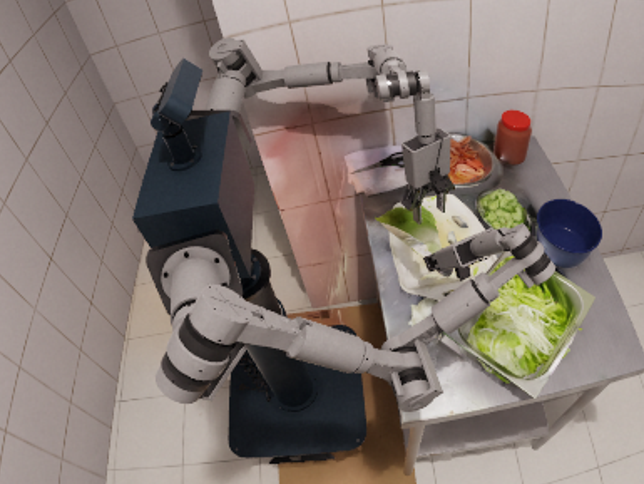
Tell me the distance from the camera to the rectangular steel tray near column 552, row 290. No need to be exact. 1.1 m
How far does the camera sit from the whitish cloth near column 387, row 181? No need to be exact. 1.4 m
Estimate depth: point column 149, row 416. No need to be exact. 2.0 m
